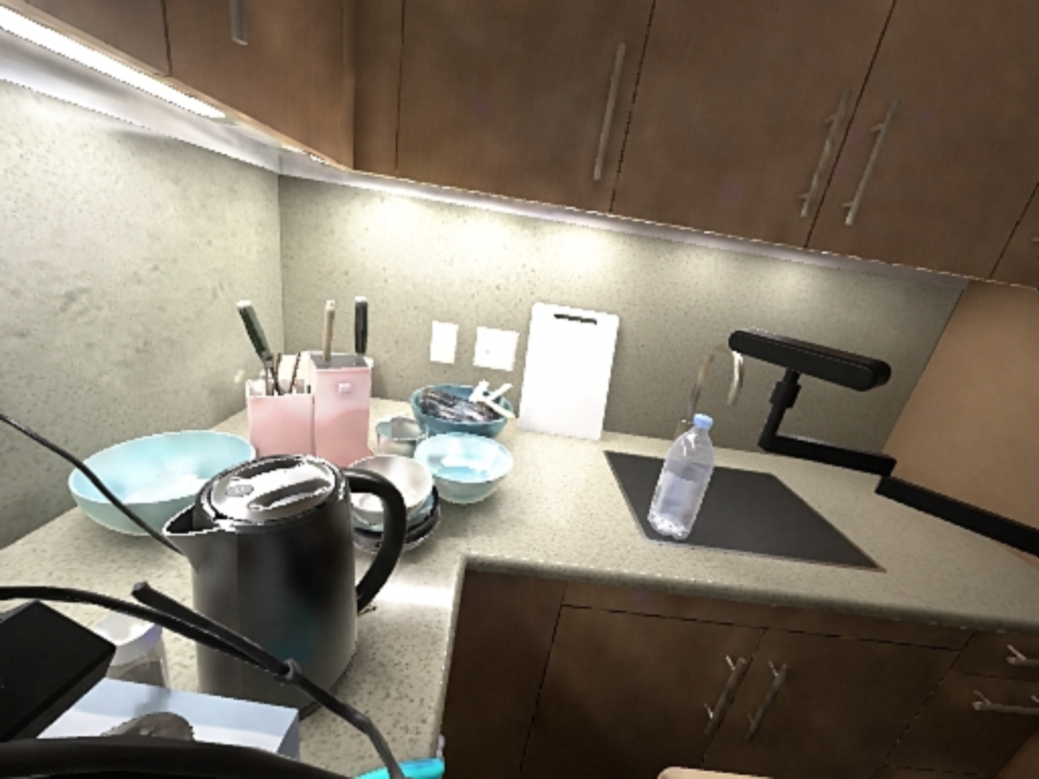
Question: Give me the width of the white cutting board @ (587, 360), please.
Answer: 245 mm

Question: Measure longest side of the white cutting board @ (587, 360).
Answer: 368 mm

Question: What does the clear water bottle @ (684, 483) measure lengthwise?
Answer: 225 mm

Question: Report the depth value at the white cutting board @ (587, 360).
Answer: 1154 mm

